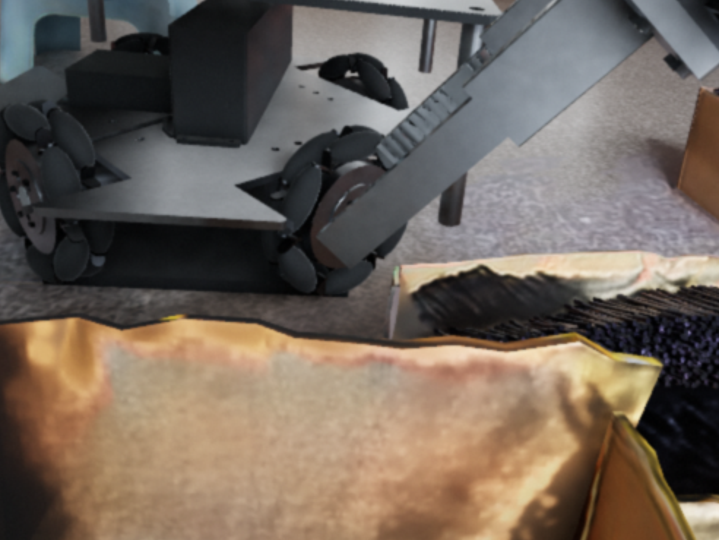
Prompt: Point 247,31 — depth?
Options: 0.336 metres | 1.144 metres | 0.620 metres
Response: 0.620 metres

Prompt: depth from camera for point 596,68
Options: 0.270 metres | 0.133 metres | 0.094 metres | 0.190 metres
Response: 0.133 metres

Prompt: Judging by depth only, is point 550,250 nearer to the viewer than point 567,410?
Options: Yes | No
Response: No

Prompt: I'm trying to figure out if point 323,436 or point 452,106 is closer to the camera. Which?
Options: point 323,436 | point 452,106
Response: point 323,436

